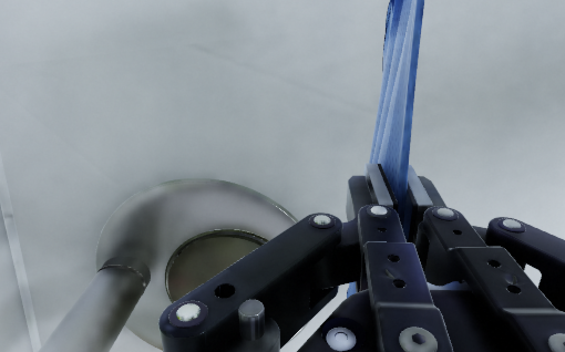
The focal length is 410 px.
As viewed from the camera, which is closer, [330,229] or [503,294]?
[503,294]

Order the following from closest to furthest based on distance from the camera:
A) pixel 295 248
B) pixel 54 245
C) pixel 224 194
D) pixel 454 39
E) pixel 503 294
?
pixel 503 294 → pixel 295 248 → pixel 454 39 → pixel 224 194 → pixel 54 245

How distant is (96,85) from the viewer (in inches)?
13.06

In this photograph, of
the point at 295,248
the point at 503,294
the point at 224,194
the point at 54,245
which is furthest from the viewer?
the point at 54,245

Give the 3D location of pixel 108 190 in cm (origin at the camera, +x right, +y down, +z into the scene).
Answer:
(-15.4, 1.3, 37.2)

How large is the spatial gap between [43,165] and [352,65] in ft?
0.903

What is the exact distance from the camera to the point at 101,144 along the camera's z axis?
0.353 metres

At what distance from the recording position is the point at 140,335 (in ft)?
1.437

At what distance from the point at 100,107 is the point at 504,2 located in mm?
319

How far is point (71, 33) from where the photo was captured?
1.037 ft

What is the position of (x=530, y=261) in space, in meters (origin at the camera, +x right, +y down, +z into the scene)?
(0.066, 0.023, 0.106)

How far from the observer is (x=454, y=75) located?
1.021 feet

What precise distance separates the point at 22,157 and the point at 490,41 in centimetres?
39.2

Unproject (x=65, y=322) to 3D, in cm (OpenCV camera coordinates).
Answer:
(-16.4, 11.2, 32.1)

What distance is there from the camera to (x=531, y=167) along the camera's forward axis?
33.9 centimetres

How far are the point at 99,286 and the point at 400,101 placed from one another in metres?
0.318

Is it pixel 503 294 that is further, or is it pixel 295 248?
pixel 295 248

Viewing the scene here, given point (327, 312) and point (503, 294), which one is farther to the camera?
point (327, 312)

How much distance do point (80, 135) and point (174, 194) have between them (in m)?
0.090

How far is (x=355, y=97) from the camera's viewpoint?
32.3 cm

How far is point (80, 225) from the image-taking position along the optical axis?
1.276 ft

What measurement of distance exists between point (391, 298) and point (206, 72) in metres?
0.275

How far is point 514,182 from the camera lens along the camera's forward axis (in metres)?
0.346
